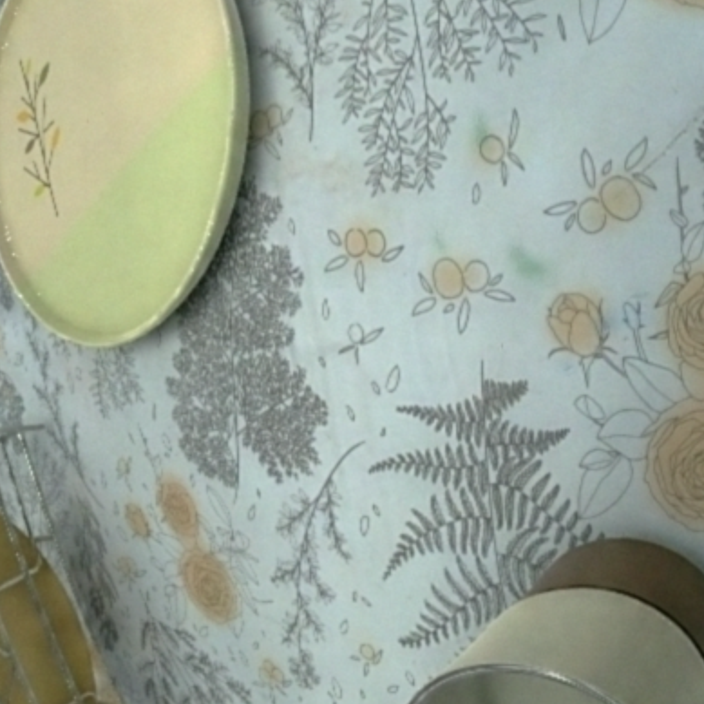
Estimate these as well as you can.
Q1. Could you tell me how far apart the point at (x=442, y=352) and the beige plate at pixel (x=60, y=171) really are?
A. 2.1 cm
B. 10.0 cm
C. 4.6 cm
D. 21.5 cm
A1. D

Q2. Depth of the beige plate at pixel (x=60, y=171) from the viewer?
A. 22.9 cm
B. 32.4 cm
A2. B

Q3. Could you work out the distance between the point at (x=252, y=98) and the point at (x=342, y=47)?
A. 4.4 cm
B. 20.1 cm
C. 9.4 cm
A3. A

